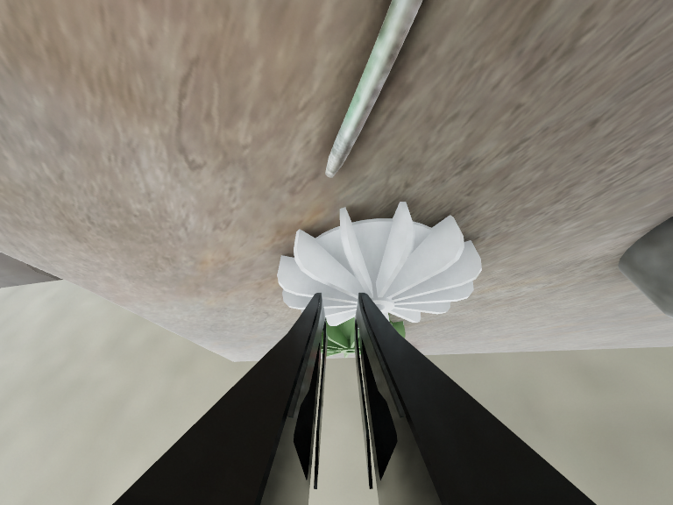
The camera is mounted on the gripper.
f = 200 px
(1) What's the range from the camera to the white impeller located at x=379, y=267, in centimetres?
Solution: The distance from the camera to the white impeller located at x=379, y=267 is 9.8 cm.
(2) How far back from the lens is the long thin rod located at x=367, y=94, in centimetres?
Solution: The long thin rod located at x=367, y=94 appears at a camera distance of 4.6 cm.
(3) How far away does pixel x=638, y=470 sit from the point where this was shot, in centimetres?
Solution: From the viewpoint of this photo, pixel x=638, y=470 is 70.3 cm away.
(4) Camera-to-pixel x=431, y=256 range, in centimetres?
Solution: The distance between the camera and pixel x=431, y=256 comes out to 8.4 cm.
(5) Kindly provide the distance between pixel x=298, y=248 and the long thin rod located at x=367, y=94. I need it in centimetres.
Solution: Pixel x=298, y=248 and the long thin rod located at x=367, y=94 sit about 5.6 cm from each other.
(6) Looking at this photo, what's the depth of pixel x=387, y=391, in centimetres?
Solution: The estimated depth of pixel x=387, y=391 from the camera is 4.3 cm.
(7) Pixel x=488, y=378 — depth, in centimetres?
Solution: As far as I can tell, pixel x=488, y=378 is 93.2 cm from the camera.
